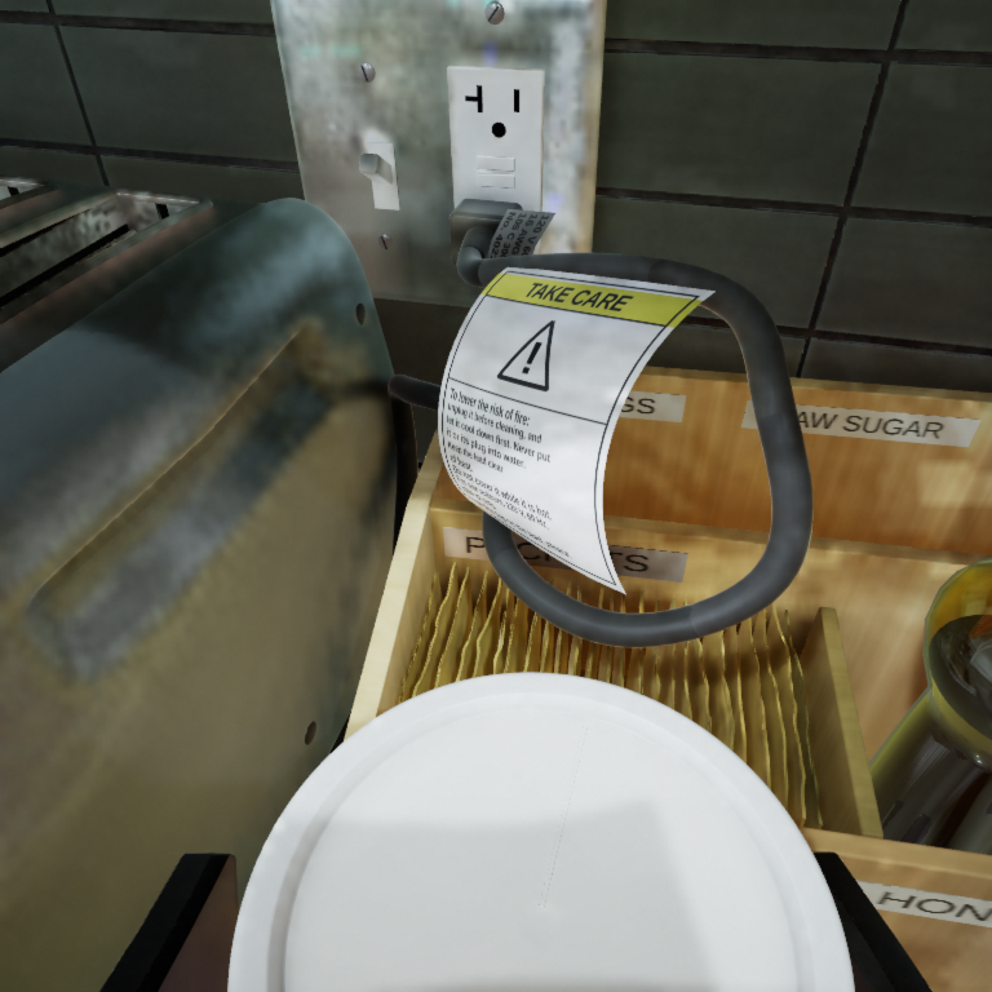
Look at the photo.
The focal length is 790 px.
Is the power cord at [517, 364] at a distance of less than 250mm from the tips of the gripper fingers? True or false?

True

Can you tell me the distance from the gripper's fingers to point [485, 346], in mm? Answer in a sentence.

The fingertips are 114mm from point [485, 346].

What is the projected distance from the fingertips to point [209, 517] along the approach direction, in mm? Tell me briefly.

About 65mm along the axis.

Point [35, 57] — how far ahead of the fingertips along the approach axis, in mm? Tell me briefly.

Something like 209mm.

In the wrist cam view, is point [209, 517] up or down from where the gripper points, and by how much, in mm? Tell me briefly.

Should be 46mm up.

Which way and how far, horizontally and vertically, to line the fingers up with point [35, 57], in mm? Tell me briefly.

183mm left and 201mm up.

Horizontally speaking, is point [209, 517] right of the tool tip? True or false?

False

